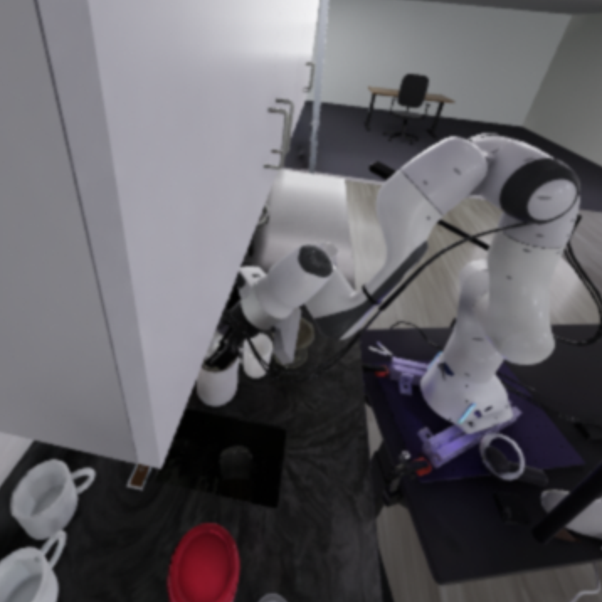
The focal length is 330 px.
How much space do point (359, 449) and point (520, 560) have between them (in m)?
0.38

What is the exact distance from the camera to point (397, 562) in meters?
1.54

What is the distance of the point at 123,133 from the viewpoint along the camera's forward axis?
12.0cm

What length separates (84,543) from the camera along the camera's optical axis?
0.66 meters

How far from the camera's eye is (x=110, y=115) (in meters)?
0.11

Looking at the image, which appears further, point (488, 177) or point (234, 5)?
point (488, 177)

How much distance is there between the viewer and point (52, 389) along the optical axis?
0.804ft

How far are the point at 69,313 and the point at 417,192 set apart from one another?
505 millimetres

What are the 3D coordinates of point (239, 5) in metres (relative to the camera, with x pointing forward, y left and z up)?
(0.214, 0.052, 0.255)

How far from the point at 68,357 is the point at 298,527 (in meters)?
0.62

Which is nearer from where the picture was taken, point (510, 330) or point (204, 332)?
point (204, 332)

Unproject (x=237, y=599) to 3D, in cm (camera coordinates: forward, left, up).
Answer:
(65.9, 10.6, -41.4)

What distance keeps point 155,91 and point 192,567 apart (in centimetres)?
56.2

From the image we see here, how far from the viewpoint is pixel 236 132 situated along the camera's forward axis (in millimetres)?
296

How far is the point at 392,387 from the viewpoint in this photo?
1099 millimetres

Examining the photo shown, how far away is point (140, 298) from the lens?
0.18 metres

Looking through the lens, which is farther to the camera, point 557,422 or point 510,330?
point 557,422
